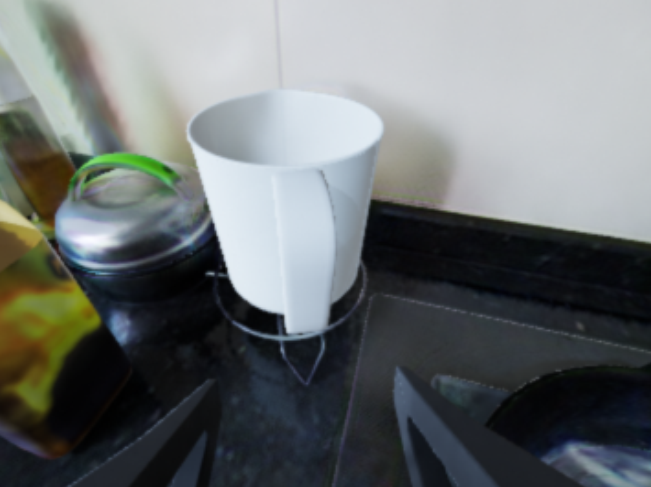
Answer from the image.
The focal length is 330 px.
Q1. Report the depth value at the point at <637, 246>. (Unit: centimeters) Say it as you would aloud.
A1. Thirty-one centimetres.

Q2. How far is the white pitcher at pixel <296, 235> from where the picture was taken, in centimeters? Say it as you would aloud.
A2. Fourteen centimetres.

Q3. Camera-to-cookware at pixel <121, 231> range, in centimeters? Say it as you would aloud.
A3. Twenty-six centimetres.

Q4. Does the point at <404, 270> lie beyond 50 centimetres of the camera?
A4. No.

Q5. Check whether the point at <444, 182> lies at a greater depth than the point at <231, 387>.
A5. Yes.

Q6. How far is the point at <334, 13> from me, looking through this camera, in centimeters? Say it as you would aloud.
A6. Twenty-six centimetres.

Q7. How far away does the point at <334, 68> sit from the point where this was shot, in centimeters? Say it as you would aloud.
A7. Twenty-eight centimetres.

